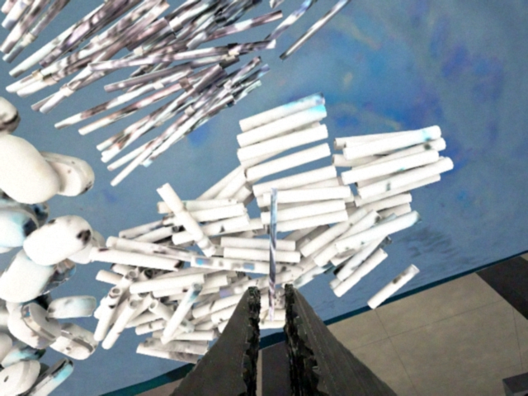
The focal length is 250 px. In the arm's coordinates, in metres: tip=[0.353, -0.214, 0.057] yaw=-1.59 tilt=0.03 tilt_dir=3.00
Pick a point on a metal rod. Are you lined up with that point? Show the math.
Metal rod: at (273, 200)
Going straight down, the gripper lands at: (268, 222)
Offset right in the picture ≈ 0.001 m
Offset up in the picture ≈ 0.028 m
Picture right, in the arm's axes = (cos(yaw), sin(yaw)) = (cos(-1.59), sin(-1.59)) = (-0.019, -1.000)
Picture up, in the arm's axes = (-sin(yaw), cos(yaw)) = (1.000, -0.019)
Move = offset right × picture right + offset up × picture up = 0.001 × (-0.019, -1.000) + 0.028 × (1.000, -0.019) = (0.028, -0.002) m
Goal = tip + move = (0.353, -0.214) + (0.028, -0.002) = (0.381, -0.216) m
Distance to move = √(0.028² + (-0.002)²) = 0.028 m
Lined up (within 0.02 m)? 0.028 ≥ 0.02, so no
